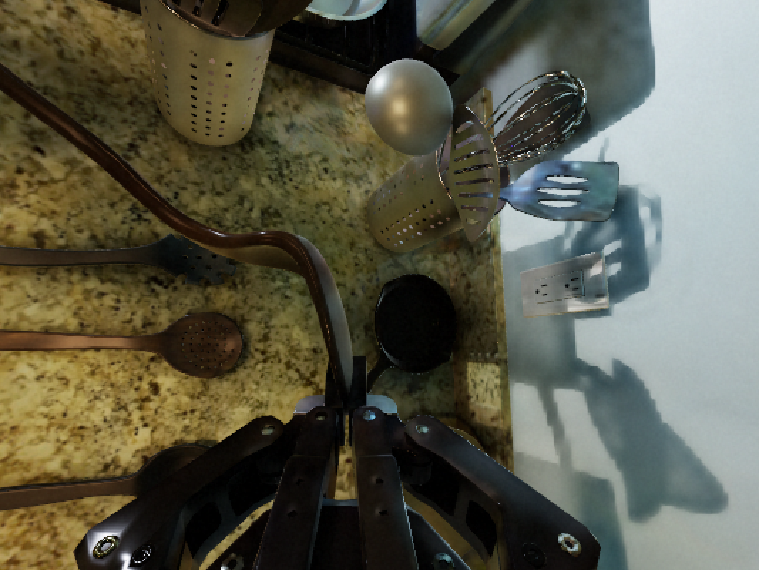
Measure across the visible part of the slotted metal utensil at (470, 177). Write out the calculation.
Physical size: about 11.6 cm
Edges: (470, 110), (470, 241)
Size in pixels = 241 - 110 = 131 px
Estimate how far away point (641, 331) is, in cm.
36.0
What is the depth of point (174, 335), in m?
0.389
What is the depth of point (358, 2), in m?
0.532
